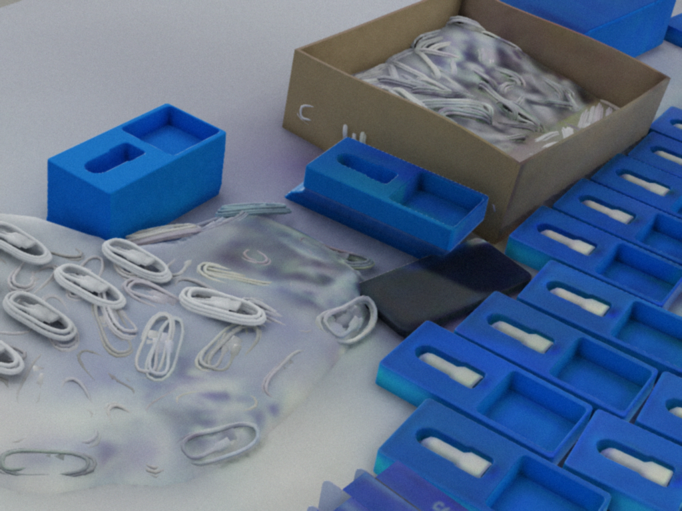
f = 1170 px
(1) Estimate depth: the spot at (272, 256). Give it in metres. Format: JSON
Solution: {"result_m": 1.07}
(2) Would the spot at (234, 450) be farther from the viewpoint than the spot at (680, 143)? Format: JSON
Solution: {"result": false}
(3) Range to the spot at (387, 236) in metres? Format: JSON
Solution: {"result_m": 1.14}
